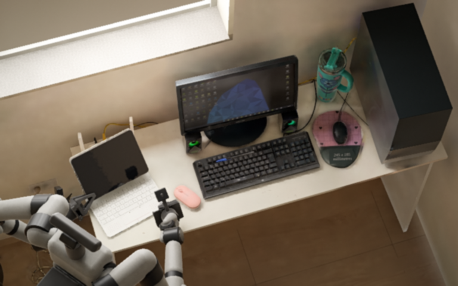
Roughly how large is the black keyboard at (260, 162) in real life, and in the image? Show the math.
True size ≈ 45.1 cm
Opposite edges: (198, 180), (313, 148)
Apparent size = √((313 − 198)² + (180 − 148)²) = 119 px
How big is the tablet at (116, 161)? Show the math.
True size ≈ 25.1 cm
Opposite edges: (79, 181), (140, 149)
Apparent size = √((140 − 79)² + (181 − 149)²) = 69 px
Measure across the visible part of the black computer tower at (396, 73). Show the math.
True size ≈ 56.6 cm
Opposite edges: (375, 10), (423, 155)
Apparent size = √((423 − 375)² + (155 − 10)²) = 153 px
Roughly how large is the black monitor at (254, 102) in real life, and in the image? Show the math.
True size ≈ 45.3 cm
Opposite edges: (179, 120), (298, 93)
Apparent size = √((298 − 179)² + (120 − 93)²) = 122 px
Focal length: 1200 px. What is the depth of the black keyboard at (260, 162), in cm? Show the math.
Distance = focal length × true size ÷ apparent size = 1200 × 45.1 ÷ 119 = 454.8 cm
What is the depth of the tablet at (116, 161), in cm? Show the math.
Distance = focal length × true size ÷ apparent size = 1200 × 25.1 ÷ 69 = 436.5 cm
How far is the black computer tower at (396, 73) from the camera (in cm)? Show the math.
Distance = focal length × true size ÷ apparent size = 1200 × 56.6 ÷ 153 = 443.9 cm
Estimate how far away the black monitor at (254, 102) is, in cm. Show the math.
Distance = focal length × true size ÷ apparent size = 1200 × 45.3 ÷ 122 = 445.6 cm
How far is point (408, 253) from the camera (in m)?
5.180
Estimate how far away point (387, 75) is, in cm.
419.7
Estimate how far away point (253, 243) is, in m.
5.184
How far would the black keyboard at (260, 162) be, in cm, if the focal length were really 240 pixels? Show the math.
Distance = focal length × true size ÷ apparent size = 240 × 45.1 ÷ 119 = 91.0 cm
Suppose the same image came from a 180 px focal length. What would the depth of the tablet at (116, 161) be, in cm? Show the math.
Distance = focal length × true size ÷ apparent size = 180 × 25.1 ÷ 69 = 65.5 cm
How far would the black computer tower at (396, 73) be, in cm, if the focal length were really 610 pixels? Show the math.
Distance = focal length × true size ÷ apparent size = 610 × 56.6 ÷ 153 = 225.7 cm
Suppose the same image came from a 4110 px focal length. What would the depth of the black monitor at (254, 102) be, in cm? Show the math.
Distance = focal length × true size ÷ apparent size = 4110 × 45.3 ÷ 122 = 1526.1 cm
